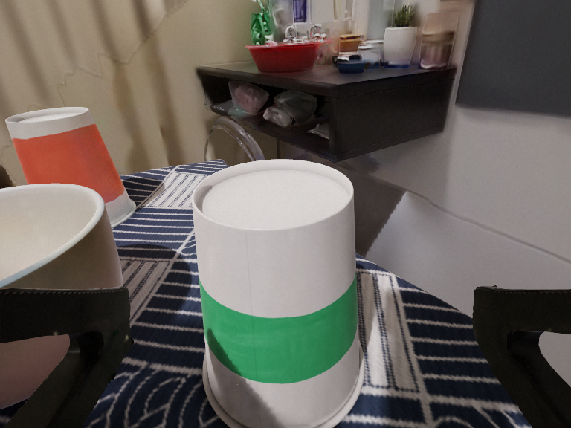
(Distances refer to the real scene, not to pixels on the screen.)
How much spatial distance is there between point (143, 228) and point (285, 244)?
21.2 cm

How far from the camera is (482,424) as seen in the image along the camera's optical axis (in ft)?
0.391

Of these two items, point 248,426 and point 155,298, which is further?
point 155,298

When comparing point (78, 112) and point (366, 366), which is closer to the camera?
point (366, 366)

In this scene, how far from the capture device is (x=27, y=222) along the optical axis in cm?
18.0

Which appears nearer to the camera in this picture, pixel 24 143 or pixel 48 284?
pixel 48 284

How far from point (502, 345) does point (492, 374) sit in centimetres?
8.9

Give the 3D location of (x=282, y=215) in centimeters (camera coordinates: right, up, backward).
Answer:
(-0.1, 0.0, -9.8)

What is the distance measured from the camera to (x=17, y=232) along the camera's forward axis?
180 millimetres

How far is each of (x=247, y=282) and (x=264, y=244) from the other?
0.015 metres

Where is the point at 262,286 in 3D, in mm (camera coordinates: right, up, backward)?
(-7, -21, -91)

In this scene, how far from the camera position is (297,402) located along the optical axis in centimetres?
11.3

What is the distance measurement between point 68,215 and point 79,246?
0.235ft

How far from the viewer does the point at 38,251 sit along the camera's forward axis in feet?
0.614

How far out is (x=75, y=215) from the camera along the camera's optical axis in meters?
0.179

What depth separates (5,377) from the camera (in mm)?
115

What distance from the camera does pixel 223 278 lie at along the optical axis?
9.5cm
